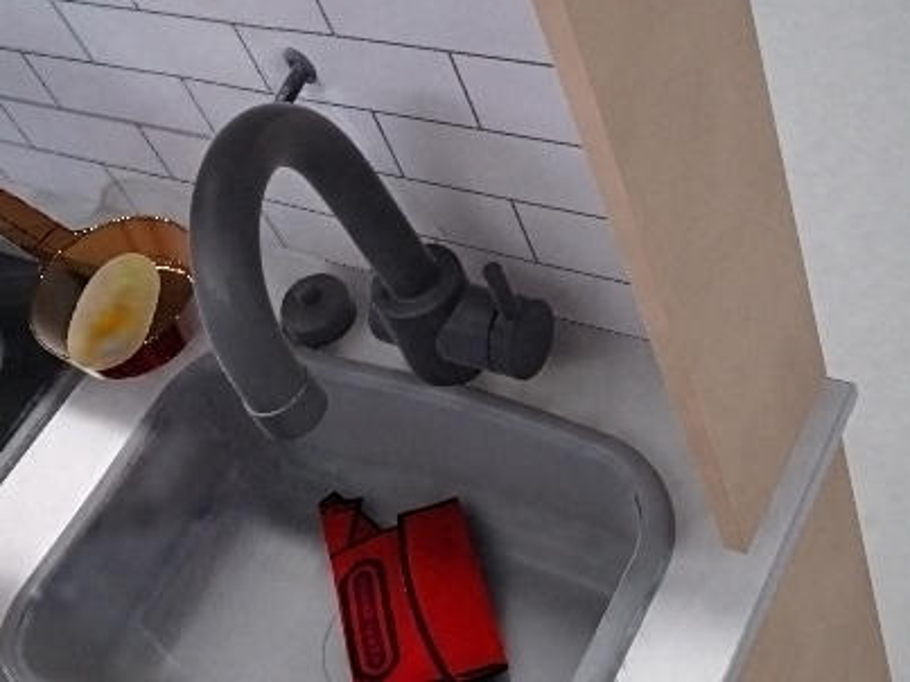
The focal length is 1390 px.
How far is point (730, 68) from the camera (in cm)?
38.8
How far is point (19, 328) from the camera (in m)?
0.669
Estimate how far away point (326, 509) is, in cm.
62.2
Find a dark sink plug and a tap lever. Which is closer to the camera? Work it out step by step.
Dark sink plug: pixel (328, 315), depth ≈ 59.7 cm
Tap lever: pixel (515, 353), depth ≈ 52.6 cm
Compare the depths: 52.6 < 59.7
Closer to the camera: tap lever
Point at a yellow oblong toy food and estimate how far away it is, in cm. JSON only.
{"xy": [127, 285], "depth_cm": 61.4}
